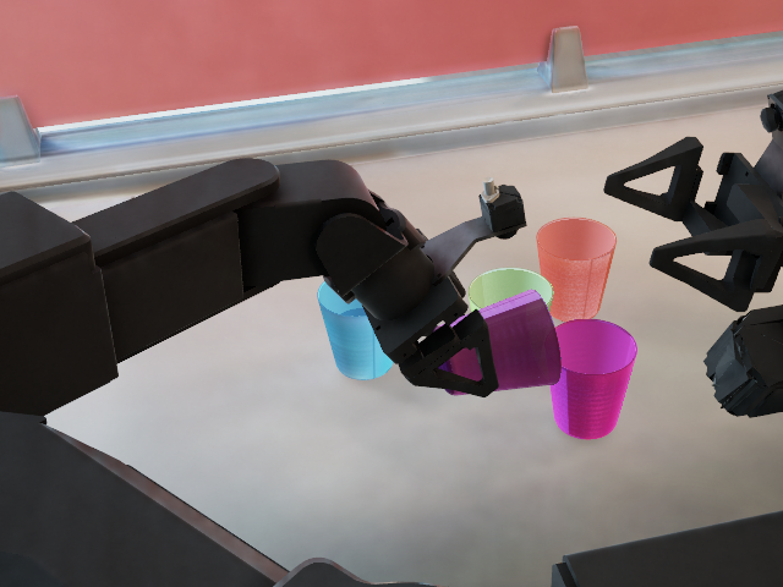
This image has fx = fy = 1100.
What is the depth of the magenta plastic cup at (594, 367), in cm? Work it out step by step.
True size ≈ 10.2 cm
Edges: (588, 440), (598, 319)
Size in the image = √((598 − 588)² + (440 − 319)²) = 121 px
Depth = focal length × true size ÷ size in the image = 1100 × 10.2 ÷ 121 = 92.7 cm
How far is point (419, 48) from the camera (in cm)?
133.6
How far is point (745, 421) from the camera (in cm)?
94.4
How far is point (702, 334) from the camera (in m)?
1.04
